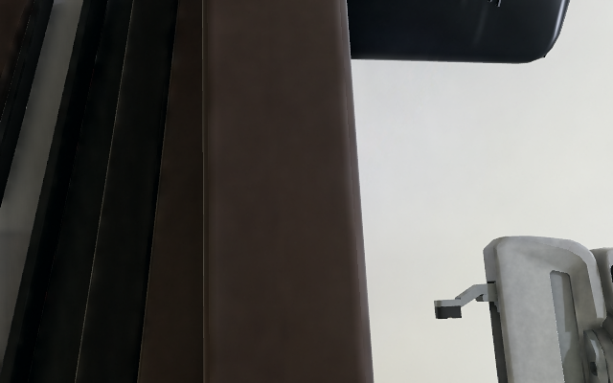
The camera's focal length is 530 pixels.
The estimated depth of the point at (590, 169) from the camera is 150.8 cm.
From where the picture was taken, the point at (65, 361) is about 13.5 cm away.
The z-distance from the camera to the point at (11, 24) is 18.0 cm.
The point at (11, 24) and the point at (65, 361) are 11.7 cm apart.
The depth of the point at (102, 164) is 16.3 cm.
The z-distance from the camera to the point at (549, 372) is 39.3 cm.
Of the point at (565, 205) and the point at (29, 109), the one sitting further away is the point at (565, 205).
